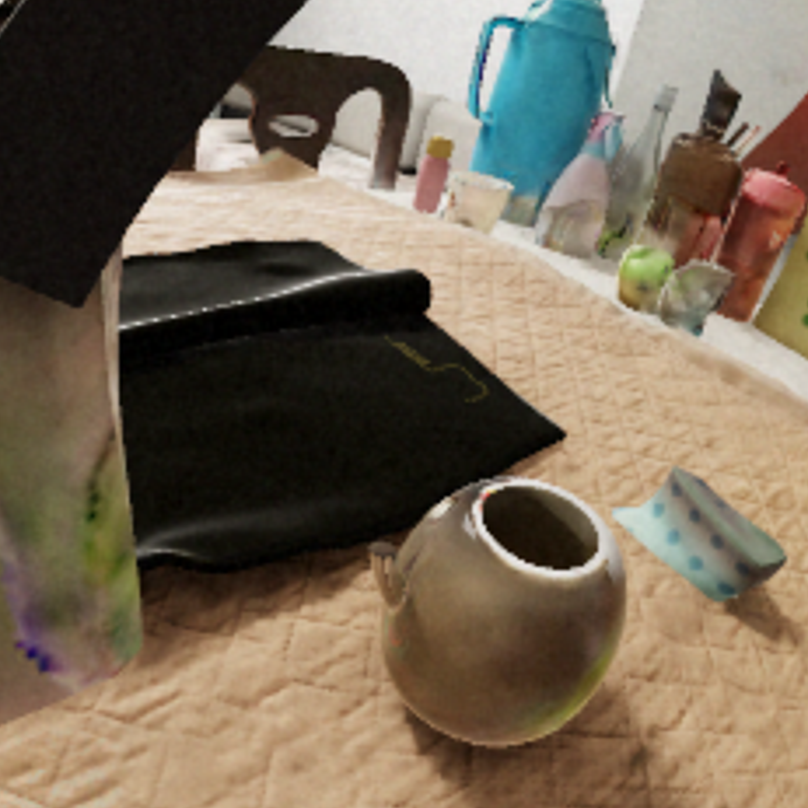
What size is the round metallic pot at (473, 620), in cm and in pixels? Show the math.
Actual size ≈ 9.0 cm
Edges: (486, 479), (520, 744)
Apparent size = sqrt((520 - 486)^2 + (744 - 479)^2) = 267 px
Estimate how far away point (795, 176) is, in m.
1.50
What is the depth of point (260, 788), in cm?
18.8
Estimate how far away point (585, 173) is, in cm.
73.6
